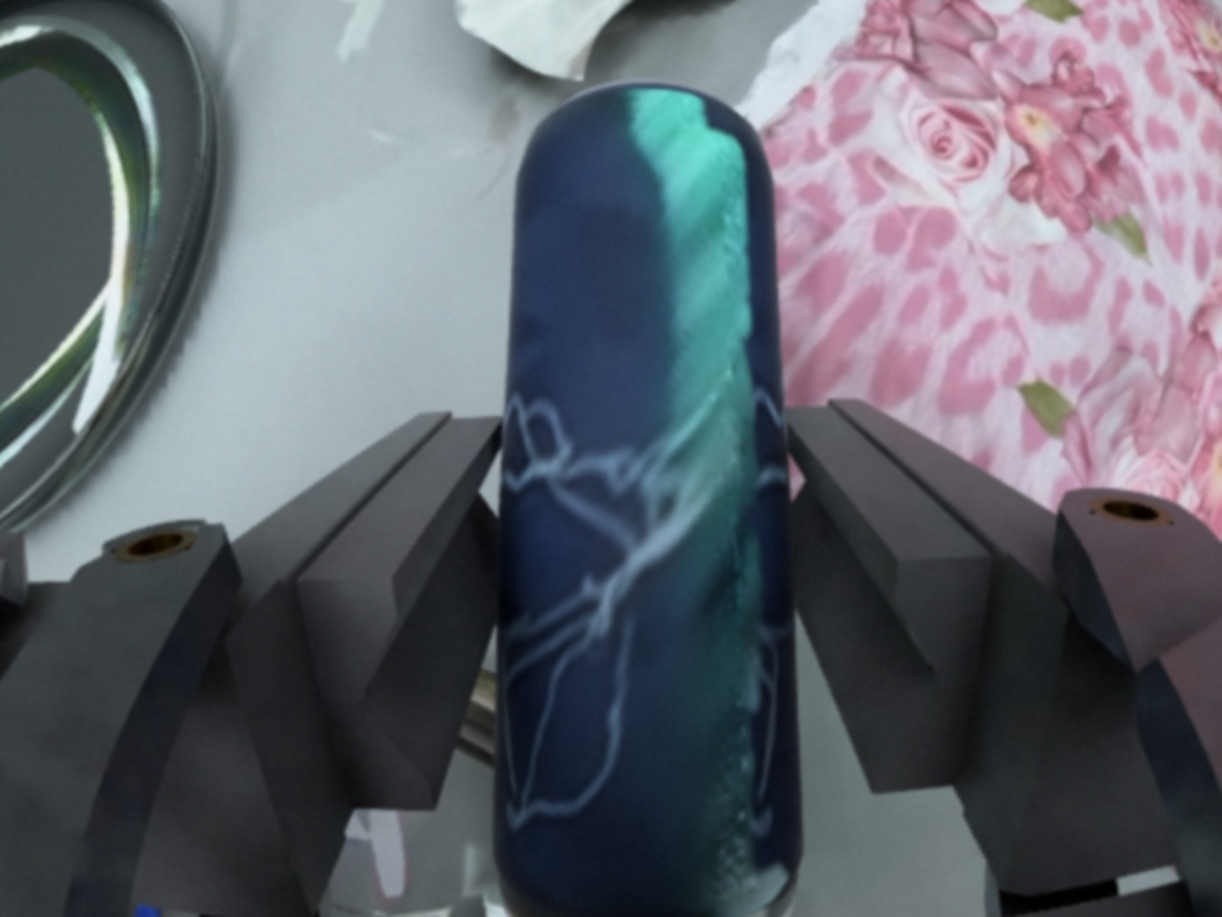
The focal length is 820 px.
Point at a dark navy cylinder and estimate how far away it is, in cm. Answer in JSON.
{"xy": [688, 737], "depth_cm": 8.4}
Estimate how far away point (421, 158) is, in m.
0.20
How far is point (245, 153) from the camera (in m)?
0.19
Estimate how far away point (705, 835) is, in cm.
8.4
